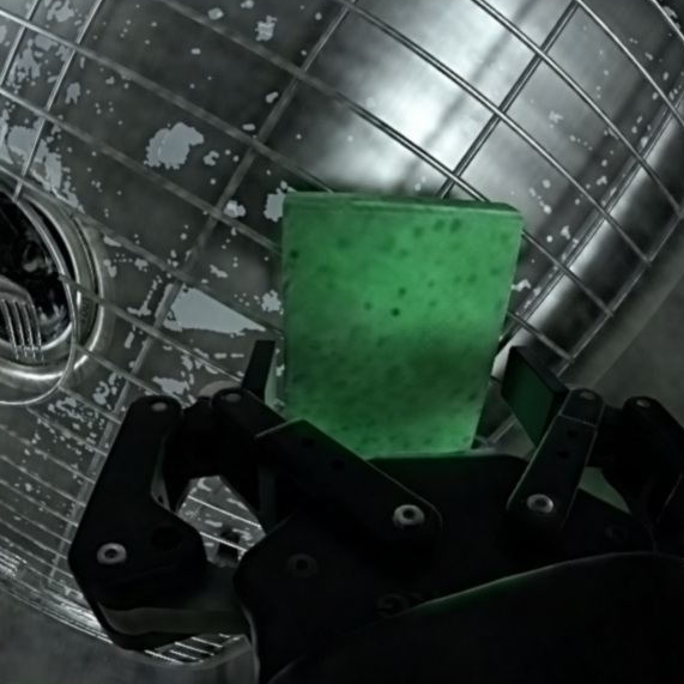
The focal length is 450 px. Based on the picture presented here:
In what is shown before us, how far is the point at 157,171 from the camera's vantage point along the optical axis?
16.1 cm

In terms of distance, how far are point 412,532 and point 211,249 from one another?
0.15 meters

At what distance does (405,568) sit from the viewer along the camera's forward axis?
0.228 ft

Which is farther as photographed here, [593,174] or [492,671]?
[593,174]

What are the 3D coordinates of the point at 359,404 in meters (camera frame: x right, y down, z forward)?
(0.007, 0.023, 0.164)

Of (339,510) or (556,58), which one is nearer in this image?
(339,510)

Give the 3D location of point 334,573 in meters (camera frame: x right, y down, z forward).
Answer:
(-0.001, 0.038, 0.068)

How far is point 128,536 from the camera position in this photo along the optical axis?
6.7 cm

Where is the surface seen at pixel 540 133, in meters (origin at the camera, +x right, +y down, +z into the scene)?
(0.082, -0.082, 0.156)

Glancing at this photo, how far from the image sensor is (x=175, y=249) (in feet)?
0.59

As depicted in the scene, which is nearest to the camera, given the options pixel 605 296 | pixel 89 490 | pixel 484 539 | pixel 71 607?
pixel 484 539

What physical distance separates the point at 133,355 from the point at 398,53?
0.18m

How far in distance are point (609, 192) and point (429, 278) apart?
103 mm

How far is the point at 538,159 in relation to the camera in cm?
16.1

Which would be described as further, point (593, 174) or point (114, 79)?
point (593, 174)

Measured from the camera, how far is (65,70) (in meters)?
0.11

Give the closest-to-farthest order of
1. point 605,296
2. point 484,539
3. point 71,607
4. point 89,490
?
1. point 484,539
2. point 605,296
3. point 89,490
4. point 71,607

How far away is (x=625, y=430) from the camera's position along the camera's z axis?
113 millimetres

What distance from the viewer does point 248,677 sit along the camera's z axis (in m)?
0.28

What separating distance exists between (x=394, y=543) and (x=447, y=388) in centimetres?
10.0

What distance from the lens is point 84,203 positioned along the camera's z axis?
0.17 meters

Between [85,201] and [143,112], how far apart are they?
0.157 ft

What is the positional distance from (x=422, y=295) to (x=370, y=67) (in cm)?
8.7
